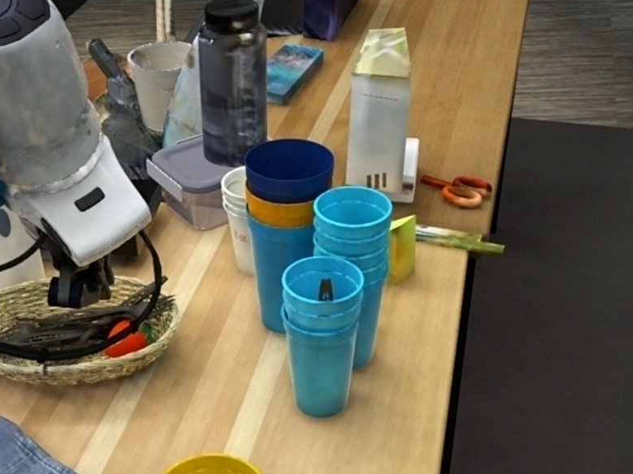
Along the camera's viewing axis, the orange scissors @ (428, 180) is 1.35 m out.
The orange cup @ (268, 216) is at a depth of 0.98 m.
The distance between the lens and the blue cup @ (301, 285) is 0.94 m.
As the crow flies, the orange scissors @ (428, 180) to the blue cup @ (301, 285) is 0.46 m.
The distance from the camera to pixel (627, 448) is 2.25 m.
Between pixel (525, 408) and the navy cup @ (313, 174), the object deeper in the scene is pixel (525, 408).
Pixel (186, 353) lies at roughly 1.05 m from the camera.
